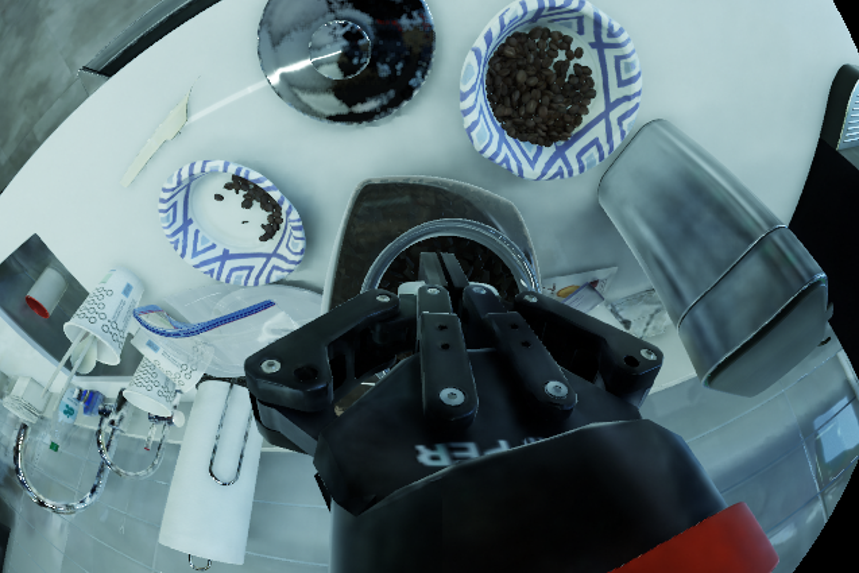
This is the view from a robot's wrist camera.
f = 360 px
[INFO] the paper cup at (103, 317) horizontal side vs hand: left
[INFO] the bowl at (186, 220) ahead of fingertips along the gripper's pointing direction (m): 0.169
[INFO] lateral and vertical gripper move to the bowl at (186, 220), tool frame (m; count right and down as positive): (-0.222, 0.018)
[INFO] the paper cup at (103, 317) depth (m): 0.344
